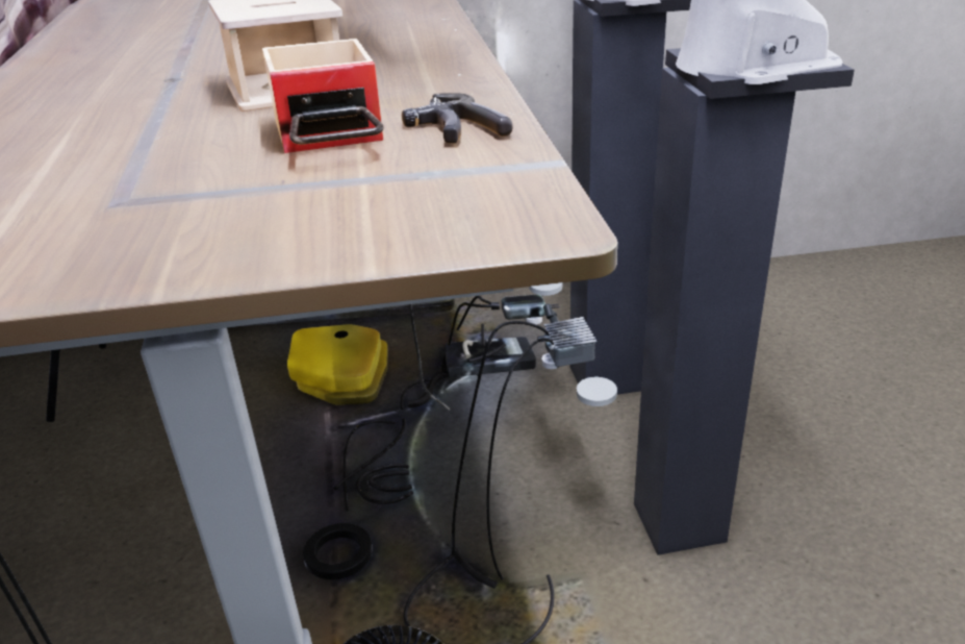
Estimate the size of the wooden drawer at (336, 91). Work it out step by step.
Physical span ~ 11.7 cm
Edge pixels: (271, 101), (377, 86)
Apparent span = sqrt((377 - 271)**2 + (101 - 86)**2) = 107 px
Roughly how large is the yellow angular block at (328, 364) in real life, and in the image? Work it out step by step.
Physical span ~ 23.7 cm
Edge pixels: (287, 364), (387, 364)
Apparent span = 387 - 287 = 100 px
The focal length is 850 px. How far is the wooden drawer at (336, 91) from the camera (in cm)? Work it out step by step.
Distance = focal length * physical span / apparent span = 850 * 11.7 / 107 = 92.9 cm
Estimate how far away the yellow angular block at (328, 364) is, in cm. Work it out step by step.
Distance = focal length * physical span / apparent span = 850 * 23.7 / 100 = 201.4 cm
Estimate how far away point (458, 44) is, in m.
1.369
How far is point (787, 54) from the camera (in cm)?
113.4
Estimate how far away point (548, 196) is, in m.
0.854
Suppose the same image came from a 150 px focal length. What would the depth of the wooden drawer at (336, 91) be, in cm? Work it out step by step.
Distance = focal length * physical span / apparent span = 150 * 11.7 / 107 = 16.4 cm
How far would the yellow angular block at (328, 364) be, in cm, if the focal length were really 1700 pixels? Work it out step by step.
Distance = focal length * physical span / apparent span = 1700 * 23.7 / 100 = 402.9 cm
